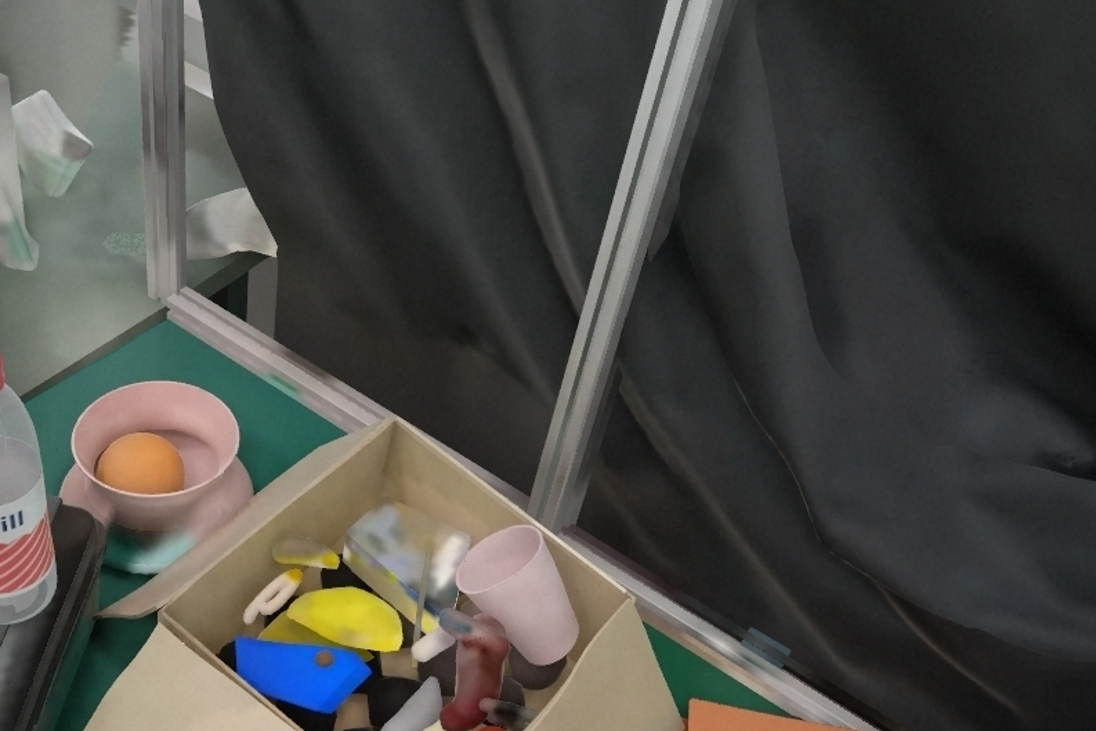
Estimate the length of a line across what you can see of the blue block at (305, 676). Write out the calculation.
True span ≈ 8.9 cm
Edges: (236, 667), (359, 684)
Apparent span = √((359 − 236)² + (684 − 667)²) = 124 px
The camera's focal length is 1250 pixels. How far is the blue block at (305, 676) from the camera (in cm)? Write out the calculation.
Distance from the camera = focal length × true span ÷ apparent span = 1250 × 8.9 ÷ 124 = 89.7 cm
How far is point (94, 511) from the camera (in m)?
1.040
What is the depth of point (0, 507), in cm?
76.7
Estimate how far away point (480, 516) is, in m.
1.035
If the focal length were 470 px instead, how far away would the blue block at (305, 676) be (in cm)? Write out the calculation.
Distance from the camera = focal length × true span ÷ apparent span = 470 × 8.9 ÷ 124 = 33.7 cm
